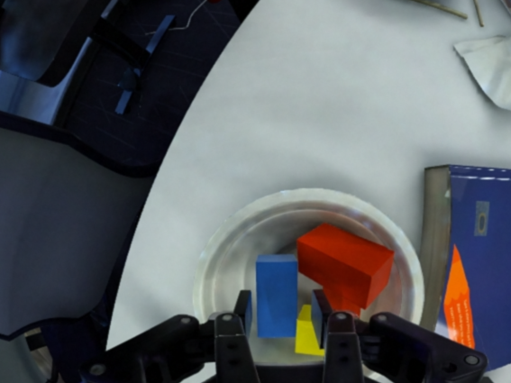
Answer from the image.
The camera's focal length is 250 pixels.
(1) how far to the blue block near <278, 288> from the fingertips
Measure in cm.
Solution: 2.0 cm.
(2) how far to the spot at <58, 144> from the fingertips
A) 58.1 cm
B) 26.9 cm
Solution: B
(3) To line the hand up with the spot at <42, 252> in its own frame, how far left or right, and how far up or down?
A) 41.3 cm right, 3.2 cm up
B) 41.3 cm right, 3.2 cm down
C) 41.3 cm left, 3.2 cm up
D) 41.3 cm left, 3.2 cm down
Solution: D
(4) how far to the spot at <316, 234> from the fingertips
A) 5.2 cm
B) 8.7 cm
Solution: A
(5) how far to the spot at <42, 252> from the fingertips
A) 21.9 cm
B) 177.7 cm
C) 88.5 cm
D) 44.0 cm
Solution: D
